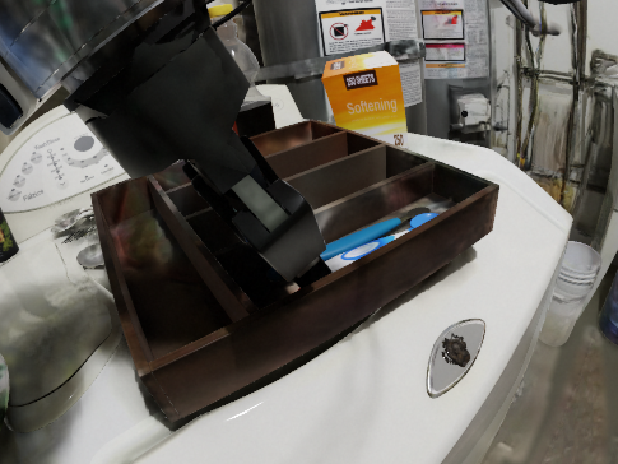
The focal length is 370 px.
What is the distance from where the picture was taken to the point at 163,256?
0.332 m

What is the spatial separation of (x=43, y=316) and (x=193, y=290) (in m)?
0.141

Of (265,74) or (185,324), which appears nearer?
(185,324)

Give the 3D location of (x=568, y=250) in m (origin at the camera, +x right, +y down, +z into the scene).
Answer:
(0.942, 0.064, 1.133)

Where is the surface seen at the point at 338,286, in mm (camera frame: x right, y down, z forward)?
(18, 32, 222)

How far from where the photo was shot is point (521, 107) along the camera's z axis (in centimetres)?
149.1

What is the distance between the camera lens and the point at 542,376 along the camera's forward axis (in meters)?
1.084

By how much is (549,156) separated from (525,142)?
145 millimetres

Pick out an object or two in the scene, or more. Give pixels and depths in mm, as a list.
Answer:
- blue utensil [370,232]: 297 mm

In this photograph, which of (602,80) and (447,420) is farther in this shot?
(602,80)

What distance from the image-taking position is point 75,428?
18.2cm

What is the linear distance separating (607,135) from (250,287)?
1.804 m

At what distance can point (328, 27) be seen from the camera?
792 millimetres

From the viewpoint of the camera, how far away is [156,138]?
133mm

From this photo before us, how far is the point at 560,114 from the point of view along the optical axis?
1.407 metres

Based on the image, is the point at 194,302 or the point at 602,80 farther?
the point at 602,80

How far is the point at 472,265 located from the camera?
33.9 centimetres

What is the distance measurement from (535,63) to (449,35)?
0.544 m
